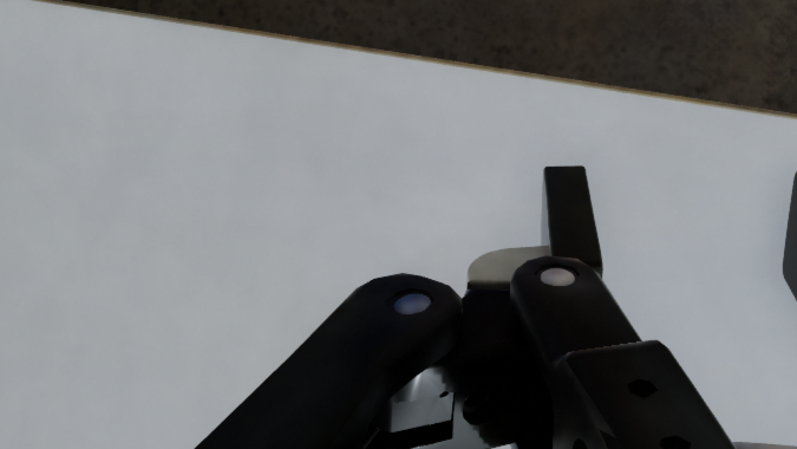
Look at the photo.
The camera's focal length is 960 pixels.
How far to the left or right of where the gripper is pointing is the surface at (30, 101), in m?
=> Left: 0.154 m.
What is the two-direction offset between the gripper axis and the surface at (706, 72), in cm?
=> Right: 9.6 cm, down: 10.8 cm.
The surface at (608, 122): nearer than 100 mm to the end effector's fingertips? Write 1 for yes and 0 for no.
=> 1
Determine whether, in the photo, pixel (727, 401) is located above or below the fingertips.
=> Below.
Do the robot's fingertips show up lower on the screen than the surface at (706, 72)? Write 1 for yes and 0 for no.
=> 1.
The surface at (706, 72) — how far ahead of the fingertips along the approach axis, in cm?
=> 41.9 cm.
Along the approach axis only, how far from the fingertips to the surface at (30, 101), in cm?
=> 8.2 cm.
